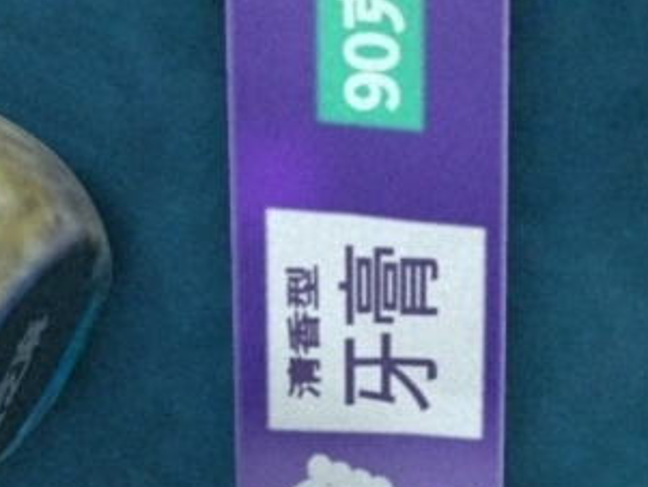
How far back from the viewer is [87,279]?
0.559 feet

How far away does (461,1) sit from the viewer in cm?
14.1

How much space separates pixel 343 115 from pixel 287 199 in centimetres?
2.1

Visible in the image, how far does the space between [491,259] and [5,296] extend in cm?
9.4

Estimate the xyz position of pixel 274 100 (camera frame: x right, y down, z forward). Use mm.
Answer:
(-10, -30, 147)

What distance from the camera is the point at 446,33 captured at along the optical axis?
142 millimetres

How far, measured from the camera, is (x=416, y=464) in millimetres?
155

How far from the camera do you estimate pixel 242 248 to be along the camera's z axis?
152 mm

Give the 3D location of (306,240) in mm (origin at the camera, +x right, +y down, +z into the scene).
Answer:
(-3, -1, 150)

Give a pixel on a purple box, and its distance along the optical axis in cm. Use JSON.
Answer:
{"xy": [341, 11], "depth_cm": 14.3}

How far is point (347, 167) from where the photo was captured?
147mm

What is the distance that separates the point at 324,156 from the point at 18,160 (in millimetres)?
62

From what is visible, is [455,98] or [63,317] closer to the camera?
[455,98]

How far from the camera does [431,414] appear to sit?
15.4 cm

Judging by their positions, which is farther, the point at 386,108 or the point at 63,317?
the point at 63,317

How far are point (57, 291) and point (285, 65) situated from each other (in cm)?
6.8

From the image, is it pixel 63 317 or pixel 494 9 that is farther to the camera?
pixel 63 317

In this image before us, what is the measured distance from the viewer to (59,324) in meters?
0.168
